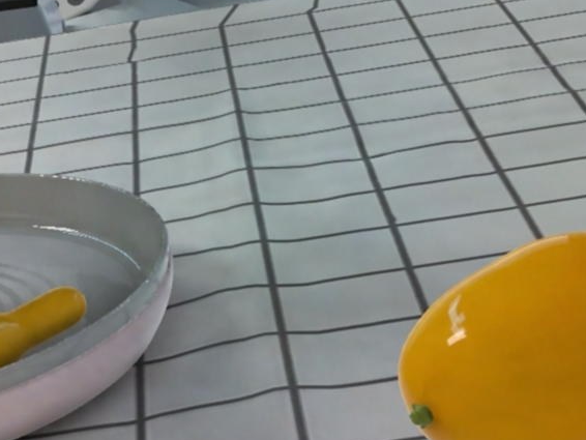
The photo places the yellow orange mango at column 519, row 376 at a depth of 0.432 m.
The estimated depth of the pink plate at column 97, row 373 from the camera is 0.530 m.
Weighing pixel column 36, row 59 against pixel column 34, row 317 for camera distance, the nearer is pixel column 34, row 317.
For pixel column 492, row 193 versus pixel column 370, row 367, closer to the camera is pixel column 370, row 367.
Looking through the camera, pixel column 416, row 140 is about 0.722 m away.
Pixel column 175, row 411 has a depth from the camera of 0.526 m.
